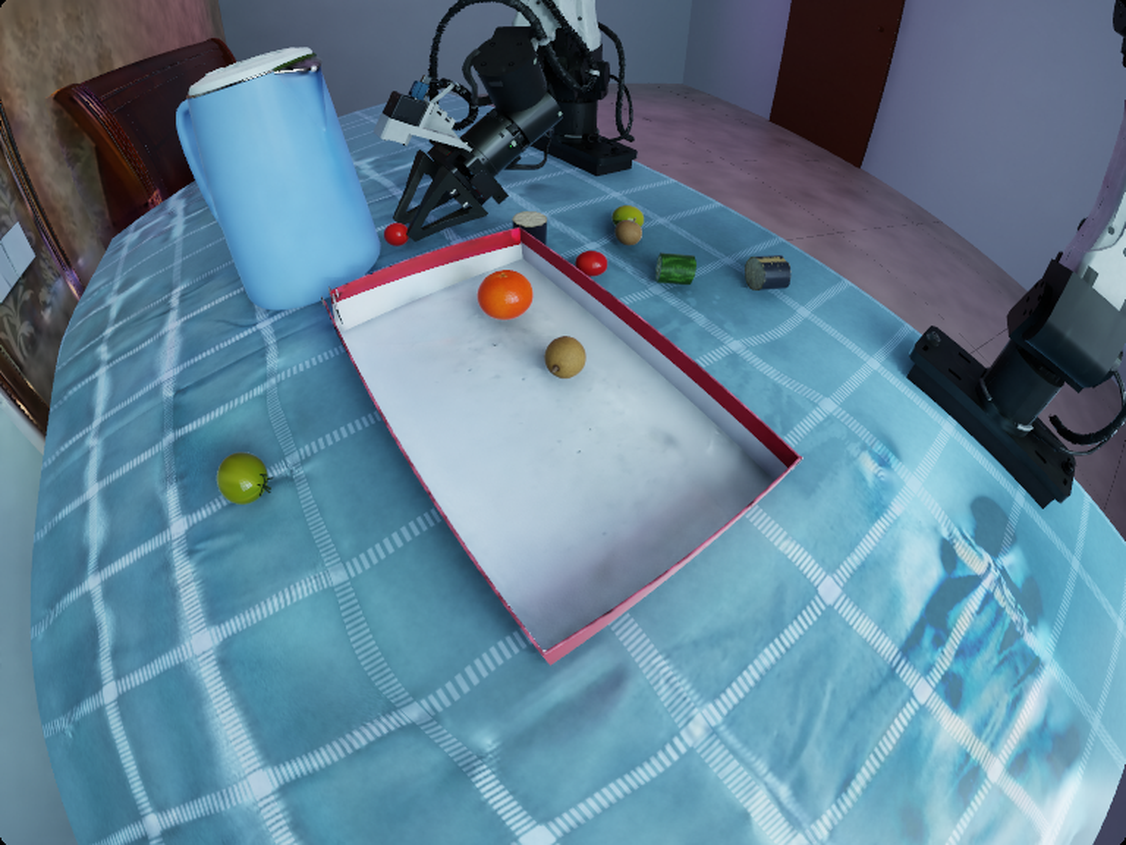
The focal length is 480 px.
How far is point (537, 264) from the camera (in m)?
0.42
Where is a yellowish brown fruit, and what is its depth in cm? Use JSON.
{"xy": [560, 363], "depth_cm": 31.2}
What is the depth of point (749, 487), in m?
0.28
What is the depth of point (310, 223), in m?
0.34
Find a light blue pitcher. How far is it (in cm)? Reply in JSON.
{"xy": [311, 222], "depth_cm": 34.5}
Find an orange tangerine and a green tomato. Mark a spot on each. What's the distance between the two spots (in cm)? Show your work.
Orange tangerine: pixel (499, 292), depth ≈ 34.5 cm
Green tomato: pixel (239, 470), depth ≈ 24.7 cm
Difference in the image plane ≈ 19.5 cm
Depth difference = 34.5 - 24.7 = 9.8 cm
Straight-line distance = √(difference in the image plane² + depth difference²) = √(19.5² + 9.8²) = 21.8 cm
